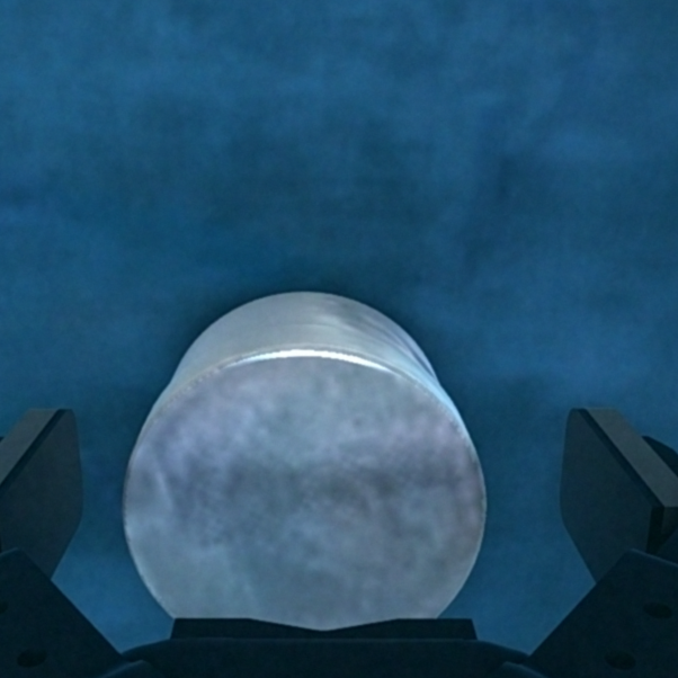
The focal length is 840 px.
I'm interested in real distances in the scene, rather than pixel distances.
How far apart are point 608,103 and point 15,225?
0.368ft

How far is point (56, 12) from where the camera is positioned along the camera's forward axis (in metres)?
0.146

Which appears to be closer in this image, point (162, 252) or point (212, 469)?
point (212, 469)

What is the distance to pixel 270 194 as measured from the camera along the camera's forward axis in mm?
157

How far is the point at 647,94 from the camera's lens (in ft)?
0.506

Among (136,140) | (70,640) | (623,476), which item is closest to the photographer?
(70,640)

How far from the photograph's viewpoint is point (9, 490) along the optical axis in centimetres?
11.2

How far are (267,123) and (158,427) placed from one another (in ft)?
0.199

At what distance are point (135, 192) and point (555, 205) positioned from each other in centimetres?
7.9

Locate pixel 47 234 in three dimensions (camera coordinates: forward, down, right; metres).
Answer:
(0.157, -0.020, -0.055)

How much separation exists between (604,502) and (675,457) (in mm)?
15

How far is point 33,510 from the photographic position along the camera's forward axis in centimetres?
12.2

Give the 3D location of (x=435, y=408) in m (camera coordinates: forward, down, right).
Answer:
(0.128, 0.011, 0.015)

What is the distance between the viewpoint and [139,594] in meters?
0.182

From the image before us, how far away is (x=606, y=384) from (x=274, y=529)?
3.05 inches

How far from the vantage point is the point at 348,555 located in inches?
5.32

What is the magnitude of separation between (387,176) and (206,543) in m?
0.074

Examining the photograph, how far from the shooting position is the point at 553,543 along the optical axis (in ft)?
0.597

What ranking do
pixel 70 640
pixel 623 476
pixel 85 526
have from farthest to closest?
pixel 85 526
pixel 623 476
pixel 70 640

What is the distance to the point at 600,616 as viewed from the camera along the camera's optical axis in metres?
0.077

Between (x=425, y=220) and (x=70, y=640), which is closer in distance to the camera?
(x=70, y=640)

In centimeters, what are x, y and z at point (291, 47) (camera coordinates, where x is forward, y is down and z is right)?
(14.9, -5.2, -0.9)

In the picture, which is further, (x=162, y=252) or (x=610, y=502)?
(x=162, y=252)
